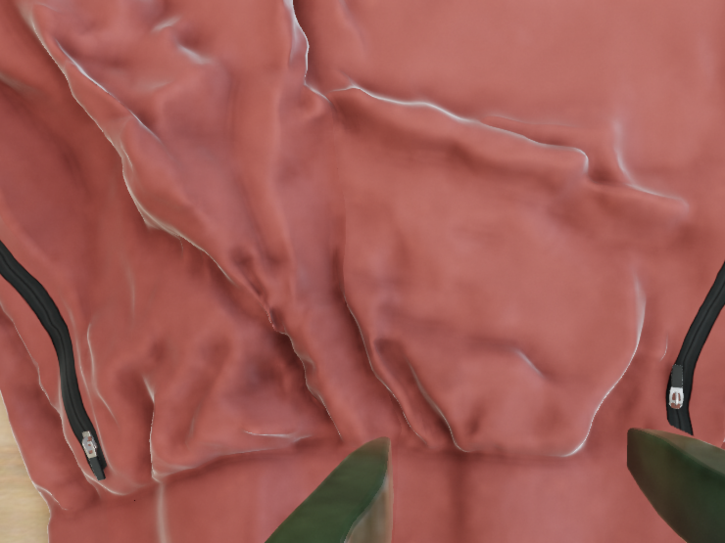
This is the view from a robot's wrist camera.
What forward advance puts the fingertips level with pixel 533,515? A rough figure will do. Write numbers in words.
seven centimetres
Pixel 305,73: how do the jaws need to move on all three axes to get there? A rough figure will do. Write numbers in words.
left seven centimetres, then up thirteen centimetres, then forward nine centimetres
how much sideways and how much vertical for the gripper to target pixel 533,515
A rough figure will do. Write numbers in words.
right three centimetres, then down five centimetres
